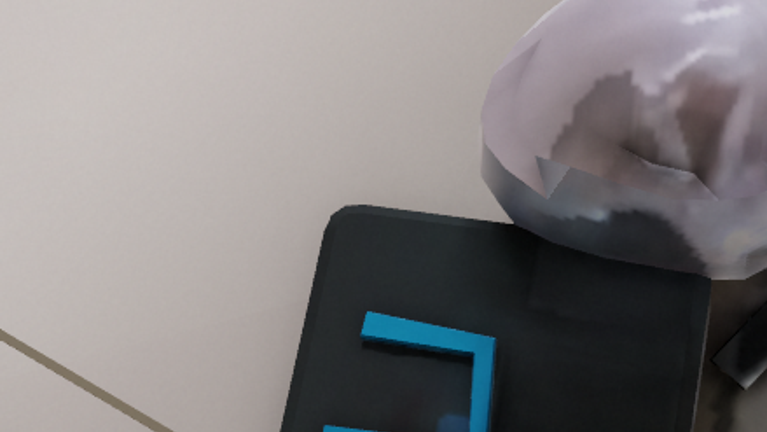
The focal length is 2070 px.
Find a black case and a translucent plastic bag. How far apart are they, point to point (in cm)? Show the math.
Black case: at (437, 404), depth ≈ 78.8 cm
Translucent plastic bag: at (649, 74), depth ≈ 76.3 cm
Offset in the image plane ≈ 14.8 cm
Depth offset = 78.8 − 76.3 = 2.5 cm
Distance = √(offset in the image plane² + depth offset²) = √(14.8² + 2.5²) = 15.0 cm
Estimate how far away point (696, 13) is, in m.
0.768
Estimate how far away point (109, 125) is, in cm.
89.4
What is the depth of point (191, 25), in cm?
91.2
